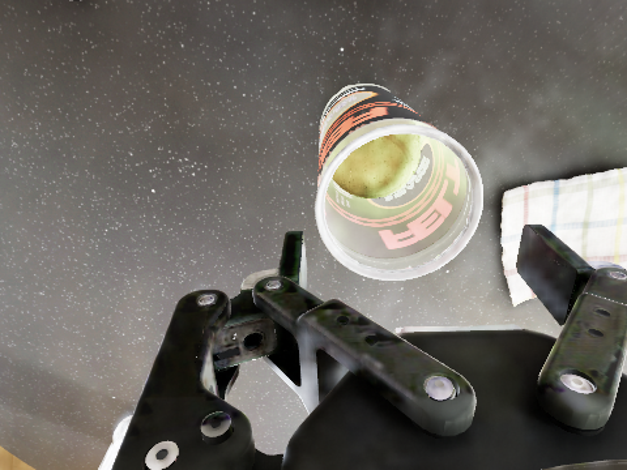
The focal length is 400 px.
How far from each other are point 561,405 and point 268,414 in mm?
534

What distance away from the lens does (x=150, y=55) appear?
0.355m

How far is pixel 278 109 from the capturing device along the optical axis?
371mm

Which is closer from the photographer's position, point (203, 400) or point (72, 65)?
point (203, 400)

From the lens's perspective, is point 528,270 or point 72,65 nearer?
point 528,270

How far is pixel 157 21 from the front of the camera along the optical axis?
343mm

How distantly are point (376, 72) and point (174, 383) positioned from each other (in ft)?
1.096

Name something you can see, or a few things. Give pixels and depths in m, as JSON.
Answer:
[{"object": "clear tube", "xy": [372, 240], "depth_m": 0.235}]

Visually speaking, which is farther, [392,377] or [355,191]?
[355,191]

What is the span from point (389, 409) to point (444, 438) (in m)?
0.011

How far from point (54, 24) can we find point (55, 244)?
0.721 feet

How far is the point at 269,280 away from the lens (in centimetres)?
11.8

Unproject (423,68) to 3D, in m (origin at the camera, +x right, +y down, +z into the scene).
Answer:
(0.098, -0.148, 0.351)

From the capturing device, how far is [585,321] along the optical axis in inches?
3.43

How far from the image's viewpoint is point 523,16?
0.331m

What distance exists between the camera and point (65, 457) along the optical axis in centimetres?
59.6

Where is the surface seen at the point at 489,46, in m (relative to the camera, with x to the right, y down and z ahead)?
(0.153, -0.164, 0.342)

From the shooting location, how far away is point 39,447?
58.7cm
